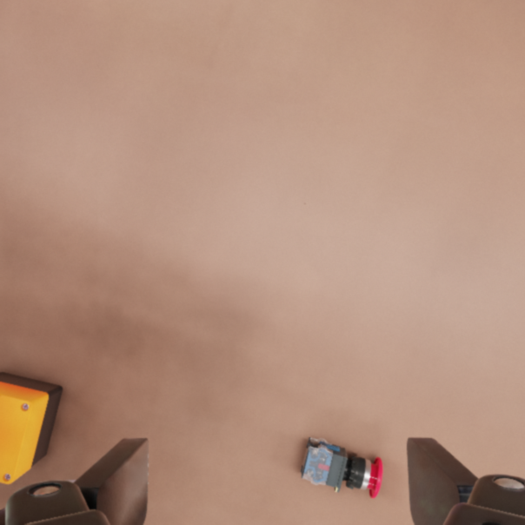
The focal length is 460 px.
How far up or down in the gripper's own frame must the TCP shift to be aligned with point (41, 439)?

In the gripper's own frame, the vertical correction needed to align with point (41, 439) is 3.6 inches down.

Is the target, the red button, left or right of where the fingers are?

The red button is positioned to the gripper's right.

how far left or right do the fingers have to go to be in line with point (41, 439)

The left/right gap between the gripper fingers and point (41, 439) measures 9.5 inches to the left.

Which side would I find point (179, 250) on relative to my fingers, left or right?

To center on point (179, 250), the arm must translate left.

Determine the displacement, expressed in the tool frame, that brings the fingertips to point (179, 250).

The fingertips will meet point (179, 250) after a gripper-frame move of 4.3 inches to the left, 4.1 inches up and 14.3 inches forward.

